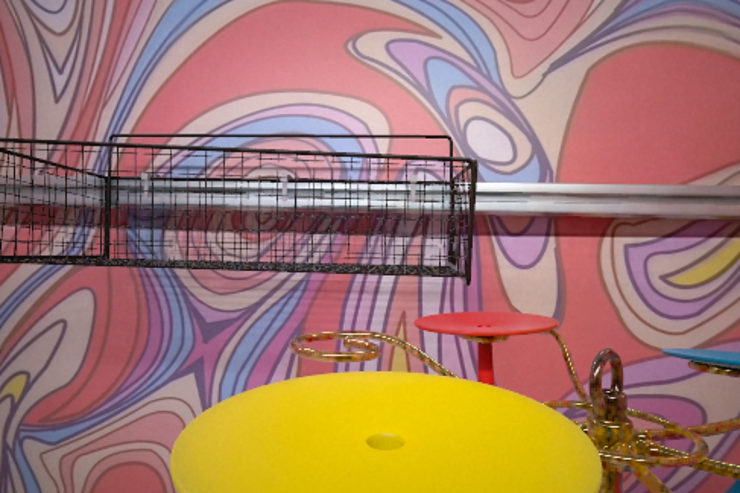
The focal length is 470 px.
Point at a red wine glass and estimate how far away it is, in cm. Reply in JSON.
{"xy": [462, 320], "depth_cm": 26.5}
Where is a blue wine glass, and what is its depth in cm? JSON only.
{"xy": [736, 356], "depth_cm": 24.0}
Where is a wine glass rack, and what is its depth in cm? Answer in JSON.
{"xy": [634, 443], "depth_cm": 15.6}
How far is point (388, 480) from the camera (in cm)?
7.2
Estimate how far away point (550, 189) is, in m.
0.459
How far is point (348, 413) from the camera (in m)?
0.101
